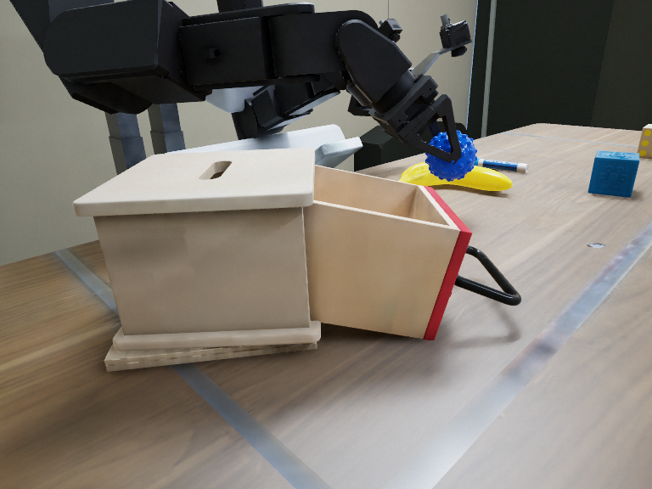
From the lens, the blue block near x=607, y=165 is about 63.2cm away.
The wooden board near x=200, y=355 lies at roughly 31.9cm from the camera.
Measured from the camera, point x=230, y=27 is 47.1cm away.
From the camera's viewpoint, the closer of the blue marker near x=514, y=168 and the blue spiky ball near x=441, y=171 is the blue spiky ball.
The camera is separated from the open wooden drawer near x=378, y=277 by 31.4cm.
